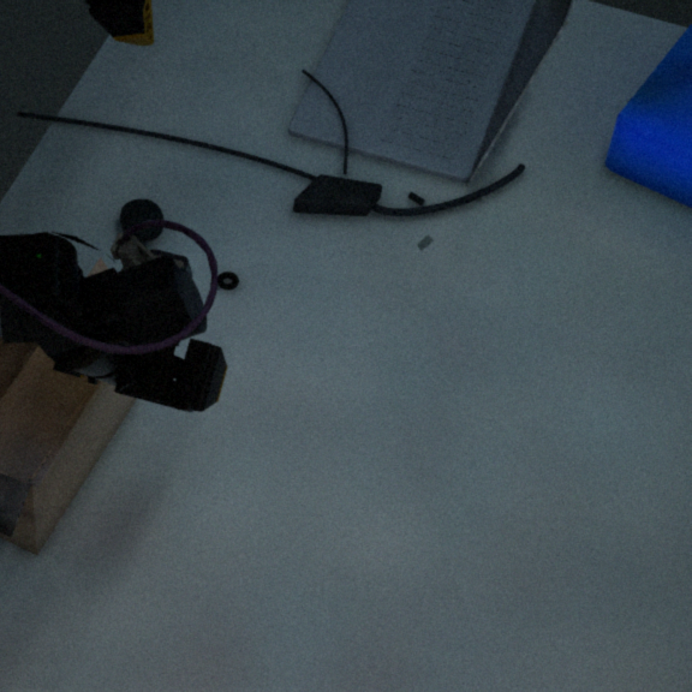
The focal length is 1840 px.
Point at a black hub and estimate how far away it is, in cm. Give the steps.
Position in the image: (324, 194)
Edge pixels: (300, 193), (380, 197)
Apparent size = sqrt((380 - 300)^2 + (197 - 193)^2) = 80 px
Physical size ≈ 9.6 cm
Distance = focal length * physical size / apparent size = 1840 * 9.6 / 80 = 220.8 cm
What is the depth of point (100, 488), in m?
1.853
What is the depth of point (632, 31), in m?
2.374
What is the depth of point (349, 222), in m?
2.119
